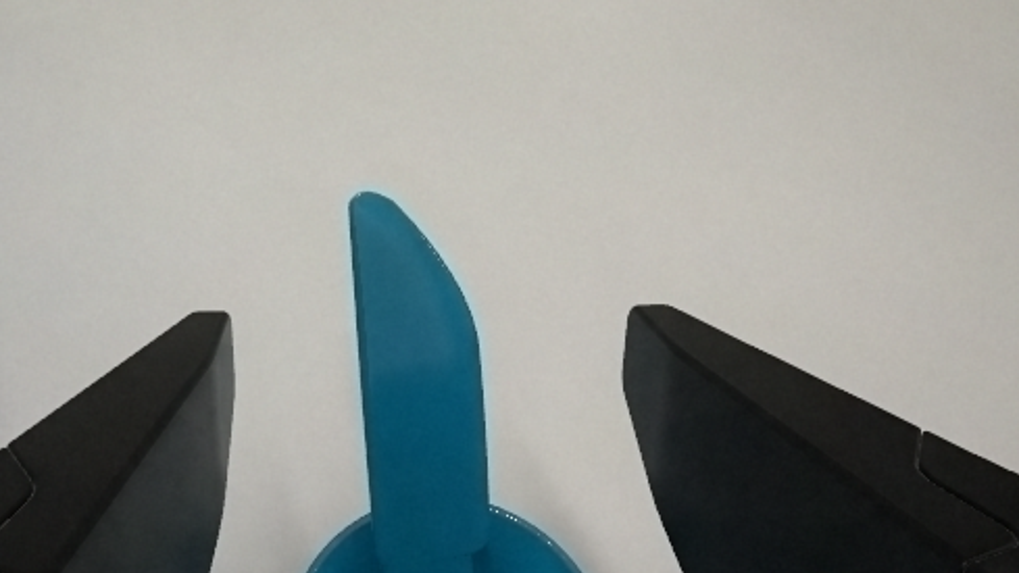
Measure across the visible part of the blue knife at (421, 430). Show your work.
Real span ≈ 1.6 cm
Endpoints: (364, 435), (485, 426)
Span in the image = √((485 - 364)² + (435 - 426)²) = 121 px
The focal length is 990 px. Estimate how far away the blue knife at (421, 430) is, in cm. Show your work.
Distance from the camera = focal length × real span / span in the image = 990 × 1.6 / 121 = 13.1 cm
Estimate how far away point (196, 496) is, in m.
0.088
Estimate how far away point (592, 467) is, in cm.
20.4
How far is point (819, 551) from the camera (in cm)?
7.1
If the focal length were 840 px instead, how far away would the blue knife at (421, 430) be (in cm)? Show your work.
Distance from the camera = focal length × real span / span in the image = 840 × 1.6 / 121 = 11.1 cm
